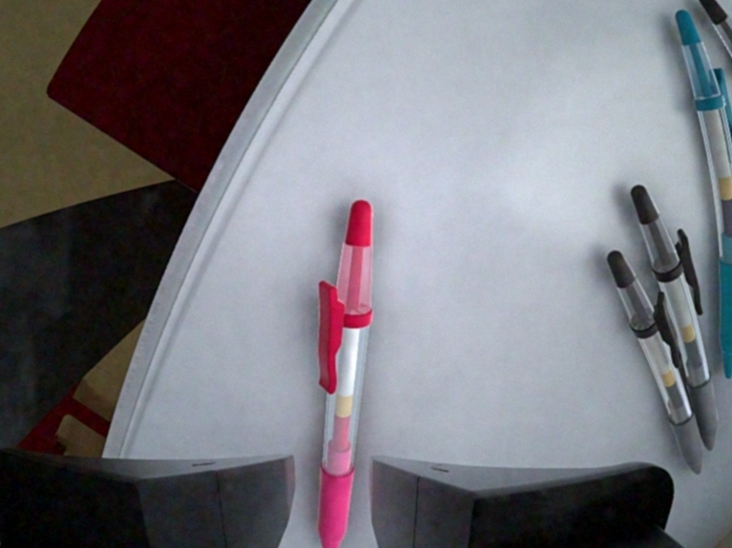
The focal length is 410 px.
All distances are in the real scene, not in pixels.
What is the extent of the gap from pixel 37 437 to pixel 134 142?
2.985 ft

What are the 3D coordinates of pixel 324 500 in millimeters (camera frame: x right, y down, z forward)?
(-14, 81, 132)

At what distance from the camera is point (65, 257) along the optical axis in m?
0.351

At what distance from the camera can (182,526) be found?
43mm

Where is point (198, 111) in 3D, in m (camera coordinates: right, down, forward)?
(-0.188, -0.185, 0.416)

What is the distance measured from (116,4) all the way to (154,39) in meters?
0.082

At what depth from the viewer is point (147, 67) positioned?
39.6 centimetres

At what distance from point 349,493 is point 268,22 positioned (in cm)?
44.9

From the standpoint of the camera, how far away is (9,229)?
0.319 m

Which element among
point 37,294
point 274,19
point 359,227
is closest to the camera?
point 359,227

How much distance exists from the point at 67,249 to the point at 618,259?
47.2cm

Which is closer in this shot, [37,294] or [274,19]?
[37,294]

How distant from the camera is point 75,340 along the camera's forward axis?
33.9 cm

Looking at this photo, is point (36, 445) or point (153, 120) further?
point (36, 445)

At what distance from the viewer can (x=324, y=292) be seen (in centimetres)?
10.7

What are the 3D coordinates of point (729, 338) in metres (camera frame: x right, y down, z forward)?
(0.146, 0.025, 0.120)

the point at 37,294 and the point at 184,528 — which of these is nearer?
the point at 184,528

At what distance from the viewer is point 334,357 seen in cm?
11.2

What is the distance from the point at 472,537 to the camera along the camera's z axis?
0.036m

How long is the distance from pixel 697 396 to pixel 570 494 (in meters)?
0.147

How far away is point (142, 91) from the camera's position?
15.93 inches

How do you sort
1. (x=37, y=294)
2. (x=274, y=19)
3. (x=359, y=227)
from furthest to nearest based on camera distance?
(x=274, y=19), (x=37, y=294), (x=359, y=227)

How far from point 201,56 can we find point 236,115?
0.276ft
